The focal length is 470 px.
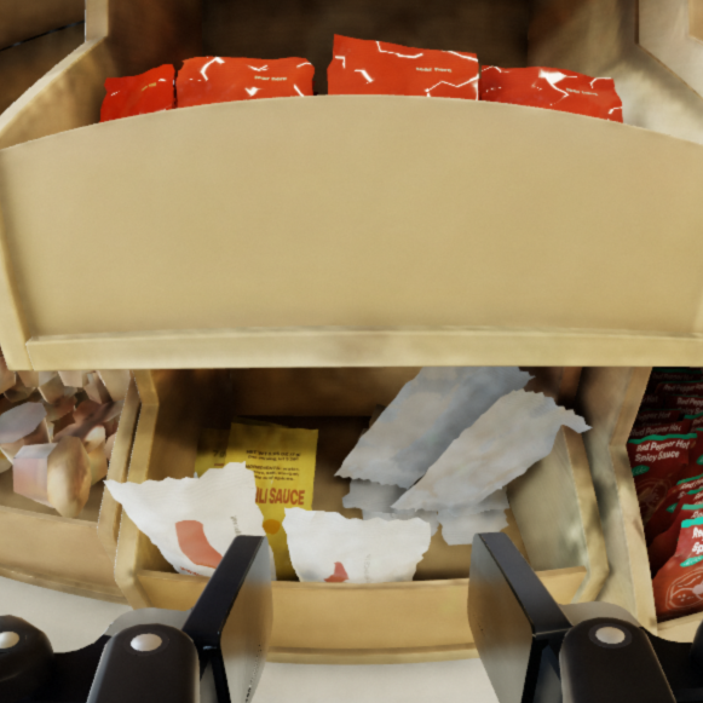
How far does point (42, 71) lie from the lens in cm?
20.0

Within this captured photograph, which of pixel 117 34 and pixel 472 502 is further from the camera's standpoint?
pixel 472 502

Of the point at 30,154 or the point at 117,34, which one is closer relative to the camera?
the point at 30,154

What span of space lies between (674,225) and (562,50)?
0.13m

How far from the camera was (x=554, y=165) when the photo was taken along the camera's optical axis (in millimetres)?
73

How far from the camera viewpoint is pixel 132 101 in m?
0.10

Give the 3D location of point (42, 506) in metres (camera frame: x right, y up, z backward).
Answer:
(-0.168, -0.081, -0.205)

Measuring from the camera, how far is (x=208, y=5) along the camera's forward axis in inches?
6.94

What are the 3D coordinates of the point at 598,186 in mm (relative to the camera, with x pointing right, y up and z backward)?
(45, 31, -75)

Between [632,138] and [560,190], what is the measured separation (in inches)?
0.73

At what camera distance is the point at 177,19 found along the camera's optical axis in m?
0.15

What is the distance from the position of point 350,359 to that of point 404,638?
117mm

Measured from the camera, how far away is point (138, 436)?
6.17 inches

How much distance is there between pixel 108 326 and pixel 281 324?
1.46 inches

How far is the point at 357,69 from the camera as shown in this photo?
0.321 ft

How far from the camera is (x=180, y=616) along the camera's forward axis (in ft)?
0.20

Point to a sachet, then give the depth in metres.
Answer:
(334, 555), 0.119 metres

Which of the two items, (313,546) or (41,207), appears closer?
(41,207)
